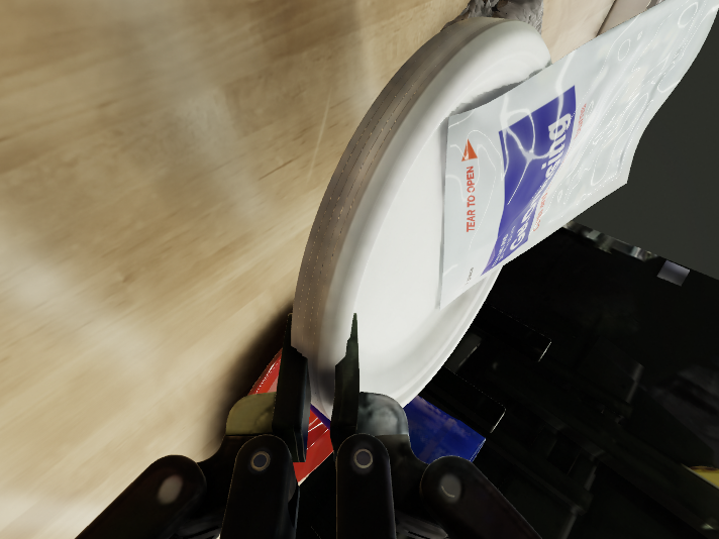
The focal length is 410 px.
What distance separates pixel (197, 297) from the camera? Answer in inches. The camera is 8.9 inches from pixel (197, 297).
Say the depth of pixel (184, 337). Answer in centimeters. 23.2 centimeters.
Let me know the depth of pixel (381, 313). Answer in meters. Roughly 0.156 meters.
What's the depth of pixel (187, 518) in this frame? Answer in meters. Roughly 0.083 meters.
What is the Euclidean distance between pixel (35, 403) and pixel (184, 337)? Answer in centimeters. approx 7.3 centimeters
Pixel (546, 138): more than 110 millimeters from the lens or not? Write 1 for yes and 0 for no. 1
